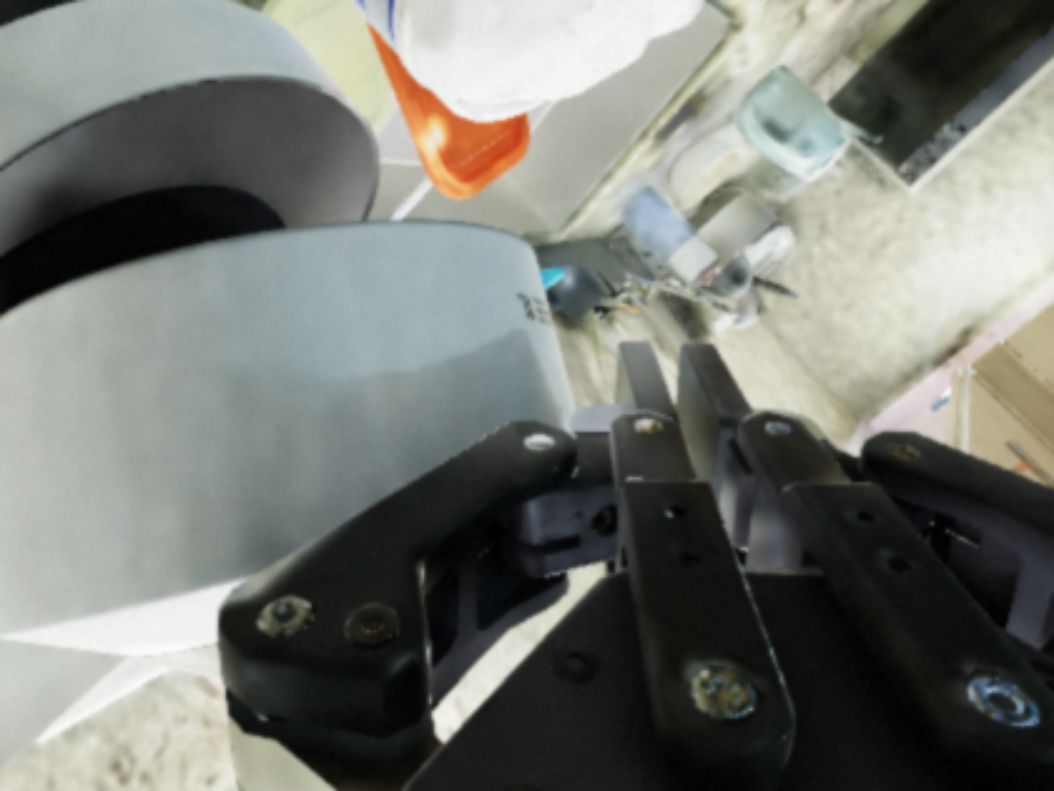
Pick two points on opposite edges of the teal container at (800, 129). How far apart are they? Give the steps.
Physical size ≈ 18.3 cm
Endpoints: (748, 90), (838, 158)
Apparent size = sqrt((838 - 748)^2 + (158 - 90)^2) = 113 px
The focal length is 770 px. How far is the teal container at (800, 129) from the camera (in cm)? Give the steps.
Depth = focal length * physical size / apparent size = 770 * 18.3 / 113 = 124.7 cm
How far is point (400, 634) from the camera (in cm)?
7.9
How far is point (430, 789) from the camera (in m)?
0.066
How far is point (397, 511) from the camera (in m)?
0.100
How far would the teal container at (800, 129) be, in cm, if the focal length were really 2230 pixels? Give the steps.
Depth = focal length * physical size / apparent size = 2230 * 18.3 / 113 = 361.1 cm
